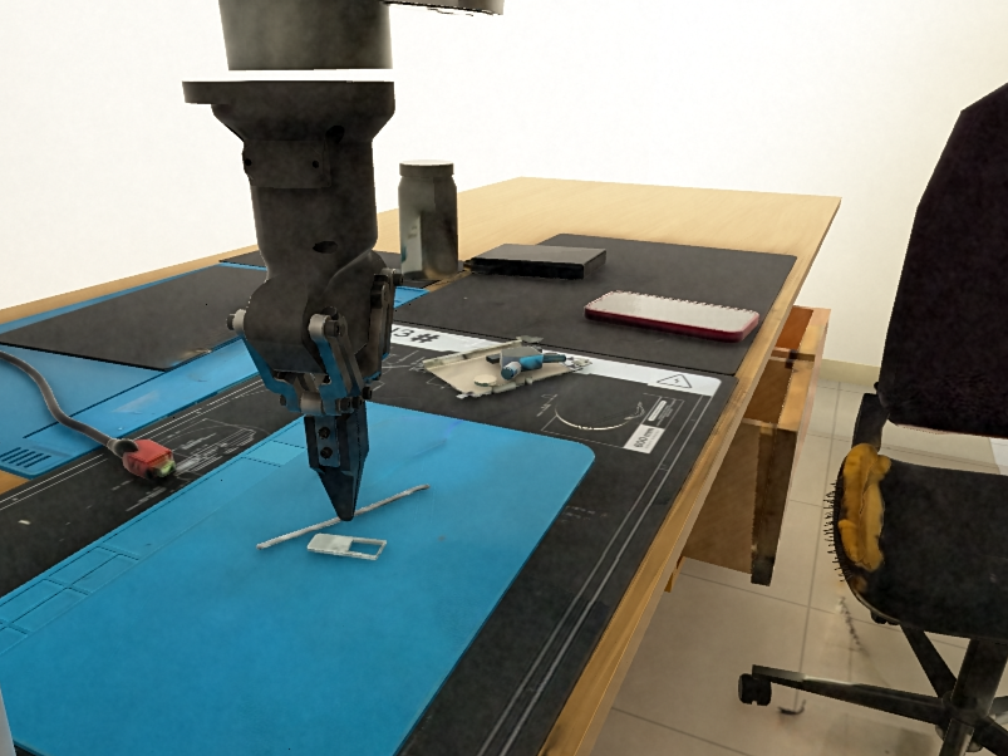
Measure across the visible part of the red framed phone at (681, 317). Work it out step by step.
Physical size: about 15.4 cm
Edge pixels: (590, 303), (753, 328)
Apparent size = sqrt((753 - 590)^2 + (328 - 303)^2) = 165 px
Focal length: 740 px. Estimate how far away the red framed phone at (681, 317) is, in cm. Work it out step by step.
Distance = focal length * physical size / apparent size = 740 * 15.4 / 165 = 69.1 cm
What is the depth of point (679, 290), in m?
0.815
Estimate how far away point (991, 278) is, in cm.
117.8
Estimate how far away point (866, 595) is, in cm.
99.2
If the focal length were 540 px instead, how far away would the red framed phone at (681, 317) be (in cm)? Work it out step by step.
Distance = focal length * physical size / apparent size = 540 * 15.4 / 165 = 50.4 cm
